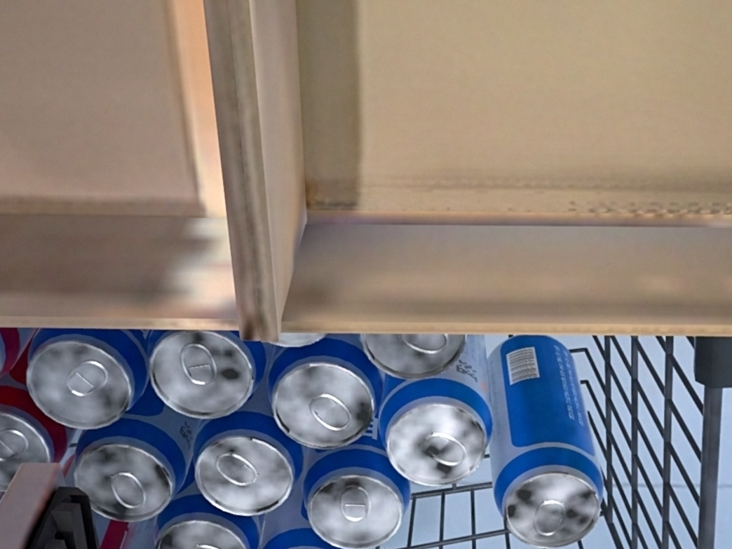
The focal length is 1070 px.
- With respect to the gripper, is the brown cardboard trays at (76, 285) located on the left or on the right?
1. right 2. left
- 2
- Determine the left-right offset of the grey wire shopping cart at (726, 369) from the fingertips.
1. right: 12.6 cm 2. left: 12.6 cm
- 1
- Need to know: does aligning with point (673, 164) require a leftward move of the jaws?
1. Yes 2. No
- 2
- You're trying to reach point (509, 68). Move left or right?
1. left 2. right
- 2
- How far forward until the jaws are level with the brown cardboard trays at (76, 285)?
1. 8.1 cm 2. 14.8 cm 3. 2.4 cm 4. 4.4 cm
- 2
- What side-to-side motion aligns the claw with point (693, 64)?
1. right: 6.8 cm 2. left: 6.8 cm
- 1
- how far ahead along the gripper direction is the grey wire shopping cart at (726, 369)
1. 47.1 cm 2. 125.9 cm 3. 77.0 cm 4. 28.8 cm
- 4
